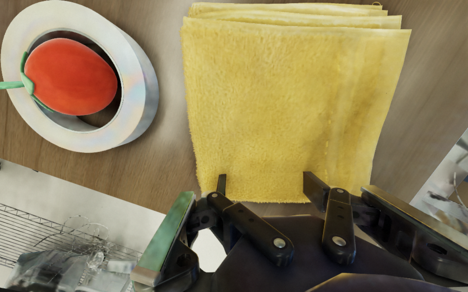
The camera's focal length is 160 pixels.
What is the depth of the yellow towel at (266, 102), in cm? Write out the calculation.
Actual size ≈ 16.4 cm
Endpoints: (186, 102), (391, 102)
Size in the image = 391 - 186 = 205 px
Depth = focal length * actual size / size in the image = 160 * 16.4 / 205 = 12.8 cm
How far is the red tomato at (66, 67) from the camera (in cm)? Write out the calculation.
Actual size ≈ 5.4 cm
Endpoints: (48, 109), (78, 42)
Size in the image = sqrt((78 - 48)^2 + (109 - 42)^2) = 73 px
Depth = focal length * actual size / size in the image = 160 * 5.4 / 73 = 11.8 cm
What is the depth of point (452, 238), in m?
0.069
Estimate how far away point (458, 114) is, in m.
0.155
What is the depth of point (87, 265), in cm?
113.4
